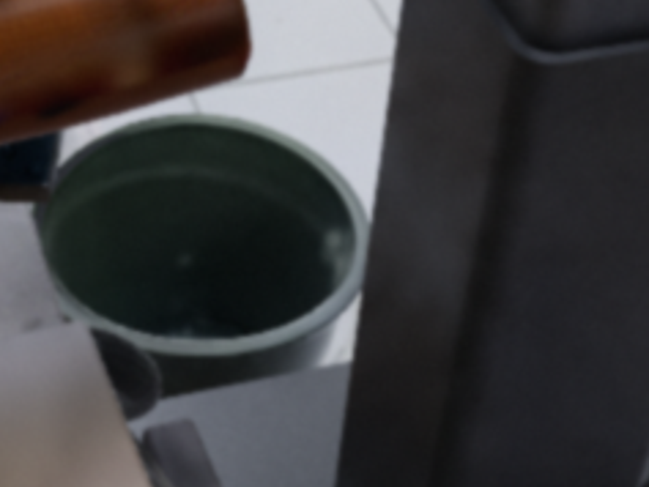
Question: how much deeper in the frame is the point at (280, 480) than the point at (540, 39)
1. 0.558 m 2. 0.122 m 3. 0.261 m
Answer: 1. 0.558 m

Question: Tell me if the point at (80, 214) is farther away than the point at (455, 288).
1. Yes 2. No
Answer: 1. Yes

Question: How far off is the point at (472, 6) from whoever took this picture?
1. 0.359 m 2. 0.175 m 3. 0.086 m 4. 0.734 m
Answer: 4. 0.734 m

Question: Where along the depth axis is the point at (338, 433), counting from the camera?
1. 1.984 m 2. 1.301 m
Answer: 2. 1.301 m

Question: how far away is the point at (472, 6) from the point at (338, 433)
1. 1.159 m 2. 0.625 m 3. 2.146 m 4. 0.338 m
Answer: 2. 0.625 m

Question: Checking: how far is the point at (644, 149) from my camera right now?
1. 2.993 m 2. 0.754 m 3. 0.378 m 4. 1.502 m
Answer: 2. 0.754 m

